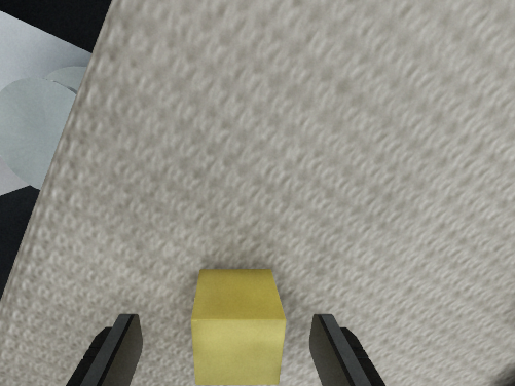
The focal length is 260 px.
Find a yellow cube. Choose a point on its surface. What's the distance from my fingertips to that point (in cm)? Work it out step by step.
Where the fingertips would meet: pixel (226, 325), depth: about 11.8 cm
Yellow cube: pixel (233, 351), depth: about 10.3 cm
Ahead = object depth - fingertip depth = 10.3 - 11.8 = -1.5 cm
Right of the fingertips: about 0.3 cm
Down from the fingertips: about 0.5 cm
Straight-line distance = sqrt(ahead^2 + right^2 + down^2) = sqrt((-1.5)^2 + 0.3^2 + 0.5^2) = 1.6 cm
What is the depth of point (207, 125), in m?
0.10
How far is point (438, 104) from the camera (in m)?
0.10
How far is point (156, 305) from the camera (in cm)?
13.9
